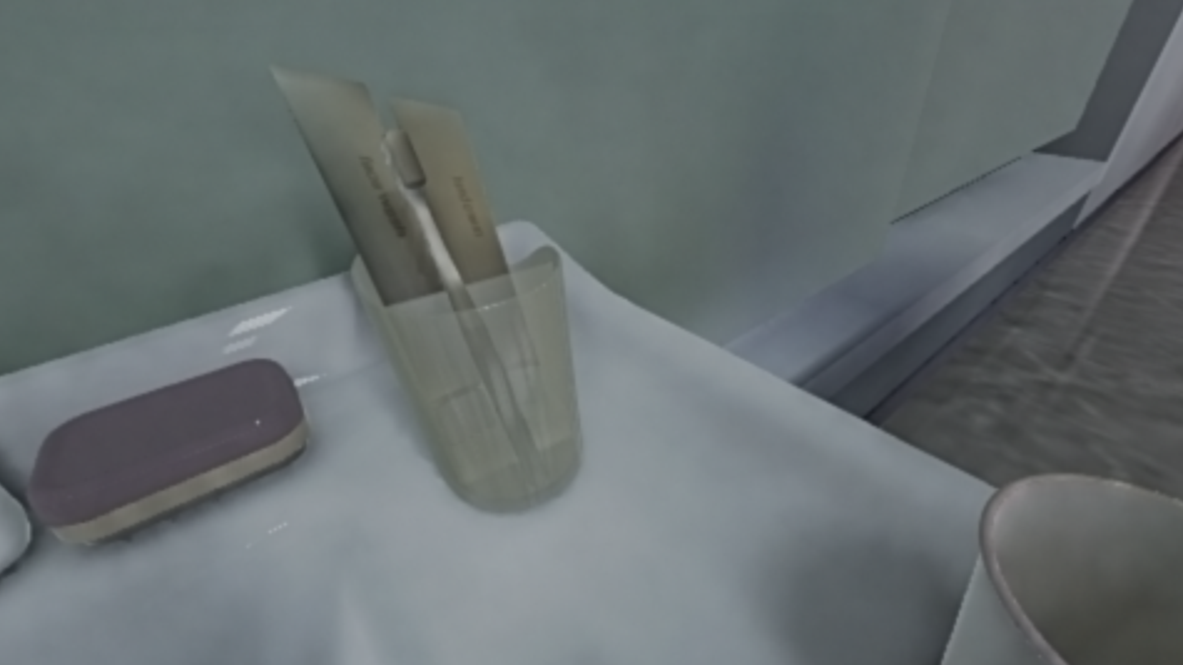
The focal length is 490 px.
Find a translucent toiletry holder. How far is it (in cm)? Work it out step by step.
Pixel: (511, 442)
Edges: (401, 387), (572, 368)
Size in the image = √((572 - 401)² + (387 - 368)²) = 172 px
Physical size ≈ 7.9 cm
Distance = focal length · physical size / size in the image = 490 · 7.9 / 172 = 22.5 cm
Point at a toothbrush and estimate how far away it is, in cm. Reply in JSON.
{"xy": [461, 300], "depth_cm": 22.9}
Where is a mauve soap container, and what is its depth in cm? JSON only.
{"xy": [247, 404], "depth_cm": 24.8}
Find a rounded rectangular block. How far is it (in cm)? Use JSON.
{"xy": [190, 494], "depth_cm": 22.8}
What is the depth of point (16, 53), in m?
0.272
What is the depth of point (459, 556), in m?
0.214
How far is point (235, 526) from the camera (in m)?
0.239
